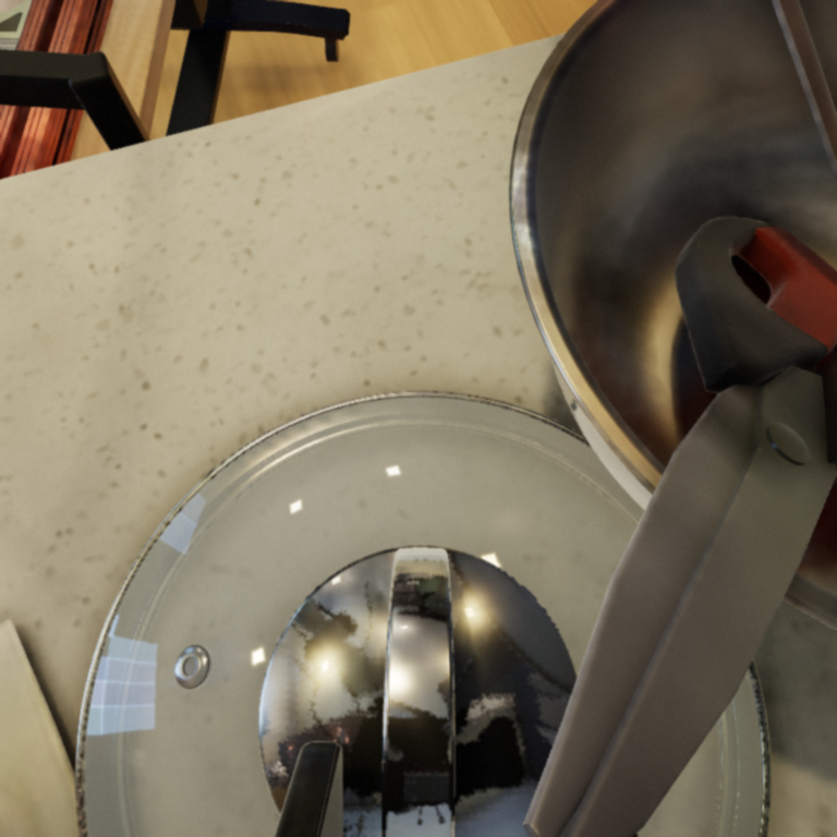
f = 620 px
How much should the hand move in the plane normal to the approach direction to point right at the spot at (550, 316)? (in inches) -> right by 0.8, up by 3.6
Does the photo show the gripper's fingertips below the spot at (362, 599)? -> Yes.
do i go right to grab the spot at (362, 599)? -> No.
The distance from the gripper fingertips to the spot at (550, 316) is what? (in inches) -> 3.7
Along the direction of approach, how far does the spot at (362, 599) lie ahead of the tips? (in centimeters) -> 3.1
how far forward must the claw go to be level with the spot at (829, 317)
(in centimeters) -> 6.4
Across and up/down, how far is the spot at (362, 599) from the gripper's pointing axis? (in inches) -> left by 0.7, up by 1.0
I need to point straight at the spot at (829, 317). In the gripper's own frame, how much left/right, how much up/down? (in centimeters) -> right by 11.1, up by 9.4
